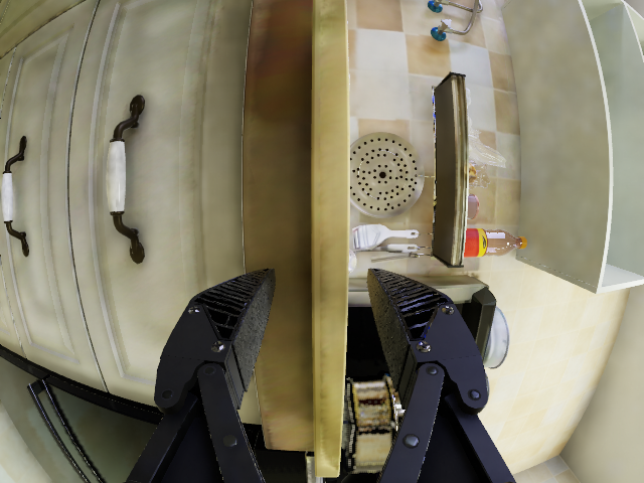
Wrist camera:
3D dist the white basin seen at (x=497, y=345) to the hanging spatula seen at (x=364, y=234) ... 19.4 inches
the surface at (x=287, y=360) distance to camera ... 8.0 inches
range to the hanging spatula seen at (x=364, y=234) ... 30.0 inches
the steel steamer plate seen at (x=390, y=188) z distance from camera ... 29.4 inches
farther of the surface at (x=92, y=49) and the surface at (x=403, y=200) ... the surface at (x=403, y=200)
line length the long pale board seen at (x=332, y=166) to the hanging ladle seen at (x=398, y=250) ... 27.4 inches
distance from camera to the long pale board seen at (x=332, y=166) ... 4.6 inches
